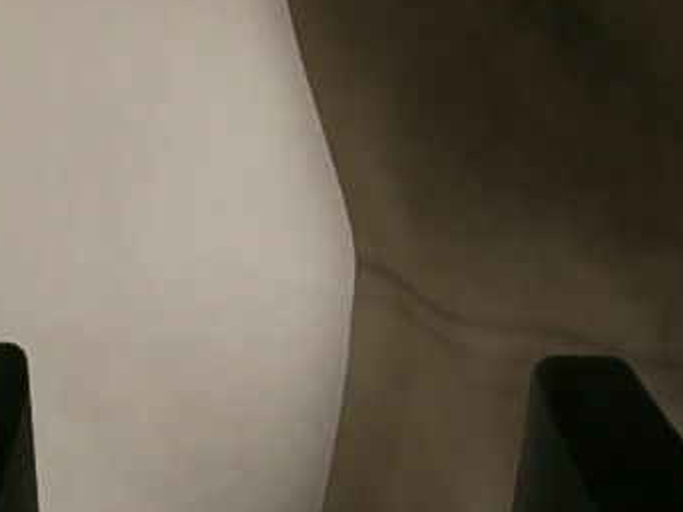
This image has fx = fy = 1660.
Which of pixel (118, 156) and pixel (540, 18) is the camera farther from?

pixel (118, 156)

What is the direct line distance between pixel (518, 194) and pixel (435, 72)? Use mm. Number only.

12

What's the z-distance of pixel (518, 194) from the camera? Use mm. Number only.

141

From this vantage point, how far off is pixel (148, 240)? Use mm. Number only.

170

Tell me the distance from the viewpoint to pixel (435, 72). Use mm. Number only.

141

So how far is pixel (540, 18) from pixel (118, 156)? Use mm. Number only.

48

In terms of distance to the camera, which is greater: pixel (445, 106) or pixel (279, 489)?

pixel (279, 489)

